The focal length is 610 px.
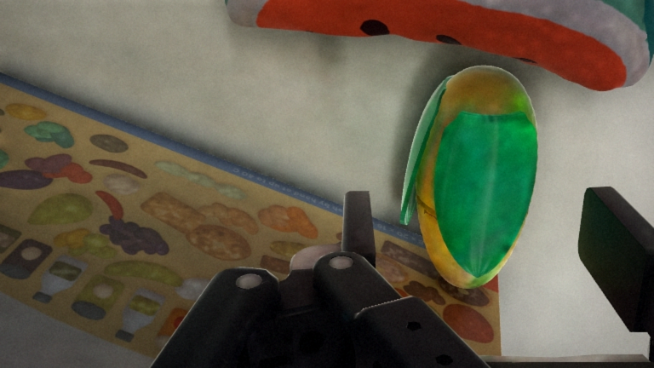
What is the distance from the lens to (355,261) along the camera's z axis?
0.407ft

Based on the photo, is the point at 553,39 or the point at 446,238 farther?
the point at 446,238

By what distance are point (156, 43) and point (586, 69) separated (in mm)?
151

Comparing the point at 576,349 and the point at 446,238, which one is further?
the point at 576,349

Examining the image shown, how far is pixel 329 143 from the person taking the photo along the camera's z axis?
9.38 inches

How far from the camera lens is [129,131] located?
246 millimetres

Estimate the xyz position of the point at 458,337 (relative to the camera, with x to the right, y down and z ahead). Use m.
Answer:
(0.020, 0.024, 0.094)

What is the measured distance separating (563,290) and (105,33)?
20.9 cm

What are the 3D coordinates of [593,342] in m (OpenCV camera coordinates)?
(0.115, 0.069, 0.264)

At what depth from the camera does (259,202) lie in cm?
23.5

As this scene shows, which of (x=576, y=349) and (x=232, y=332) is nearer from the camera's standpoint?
(x=232, y=332)

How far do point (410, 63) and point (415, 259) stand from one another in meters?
0.075

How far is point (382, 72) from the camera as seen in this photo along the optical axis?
0.715 ft

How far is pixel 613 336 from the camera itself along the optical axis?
260 mm

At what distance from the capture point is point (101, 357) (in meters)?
0.163

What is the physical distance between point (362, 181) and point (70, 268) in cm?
11.3

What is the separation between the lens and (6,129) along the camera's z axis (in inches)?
8.78
